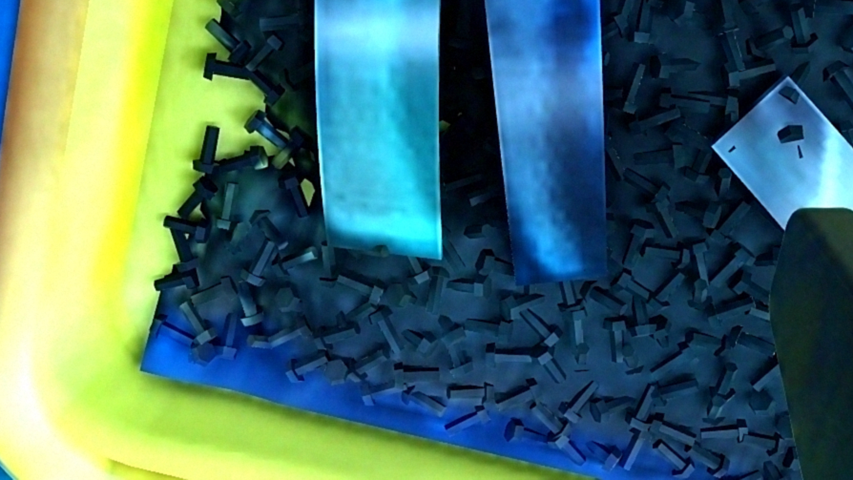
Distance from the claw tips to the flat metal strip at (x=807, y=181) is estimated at 94 millimeters.
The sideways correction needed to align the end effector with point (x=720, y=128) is 49 millimeters right.
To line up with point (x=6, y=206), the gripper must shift left.
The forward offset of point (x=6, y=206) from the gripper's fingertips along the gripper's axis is 53 millimeters.
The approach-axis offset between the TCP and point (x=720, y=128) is 68 millimeters.
